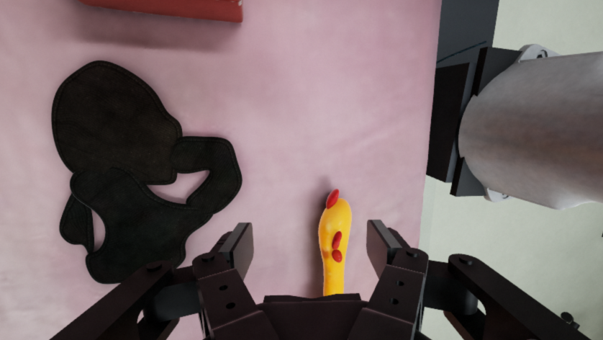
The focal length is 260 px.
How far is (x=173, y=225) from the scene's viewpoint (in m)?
0.249

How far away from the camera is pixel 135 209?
0.238 m

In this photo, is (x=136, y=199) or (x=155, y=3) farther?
(x=136, y=199)

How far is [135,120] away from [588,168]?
1.204ft

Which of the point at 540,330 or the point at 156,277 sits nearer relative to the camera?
the point at 540,330

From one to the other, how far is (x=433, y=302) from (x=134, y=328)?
0.341 ft

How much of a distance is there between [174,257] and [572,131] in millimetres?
370

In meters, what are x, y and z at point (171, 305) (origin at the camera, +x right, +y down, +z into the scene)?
(-0.048, 0.051, 0.097)

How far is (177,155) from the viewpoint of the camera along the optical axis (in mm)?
236

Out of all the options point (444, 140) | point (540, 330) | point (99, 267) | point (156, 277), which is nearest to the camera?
point (540, 330)

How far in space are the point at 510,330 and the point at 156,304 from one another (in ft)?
0.377

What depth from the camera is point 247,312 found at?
0.066m

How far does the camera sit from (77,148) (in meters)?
0.220

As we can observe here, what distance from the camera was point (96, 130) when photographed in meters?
0.219

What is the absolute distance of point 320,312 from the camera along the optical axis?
2.90 inches

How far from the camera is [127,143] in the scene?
0.225 meters

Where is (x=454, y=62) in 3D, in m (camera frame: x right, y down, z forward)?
(0.524, -0.365, 0.866)
